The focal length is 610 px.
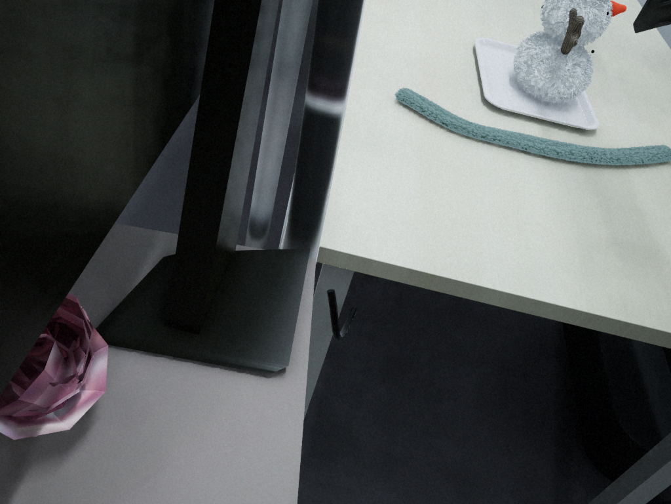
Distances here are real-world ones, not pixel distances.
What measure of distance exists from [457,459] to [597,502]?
1.026 feet

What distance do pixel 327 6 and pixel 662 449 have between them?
90.6 cm

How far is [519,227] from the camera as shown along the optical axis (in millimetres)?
760

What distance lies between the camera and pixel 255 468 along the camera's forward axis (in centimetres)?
44.0

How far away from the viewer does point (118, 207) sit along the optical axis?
34.9 cm

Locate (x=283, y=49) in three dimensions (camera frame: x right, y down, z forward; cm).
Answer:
(-4.5, -17.3, 51.8)

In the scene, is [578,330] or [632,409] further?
[578,330]

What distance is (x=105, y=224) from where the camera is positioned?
1.104 ft

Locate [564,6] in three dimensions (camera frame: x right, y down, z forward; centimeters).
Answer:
(35.7, -38.3, 94.5)

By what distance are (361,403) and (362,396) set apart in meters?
0.022

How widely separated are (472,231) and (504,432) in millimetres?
863

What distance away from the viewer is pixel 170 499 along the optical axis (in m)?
0.412

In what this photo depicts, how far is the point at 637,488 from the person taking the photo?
102.4 cm

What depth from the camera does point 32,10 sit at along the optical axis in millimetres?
212

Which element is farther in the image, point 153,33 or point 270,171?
point 270,171

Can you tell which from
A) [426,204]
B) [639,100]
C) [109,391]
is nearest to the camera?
[109,391]

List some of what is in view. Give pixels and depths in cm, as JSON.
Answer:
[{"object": "plush snowman", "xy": [573, 25], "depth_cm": 91.3}, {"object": "teal scarf", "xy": [652, 157], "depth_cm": 94.1}]

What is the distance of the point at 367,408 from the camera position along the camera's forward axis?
4.585 ft
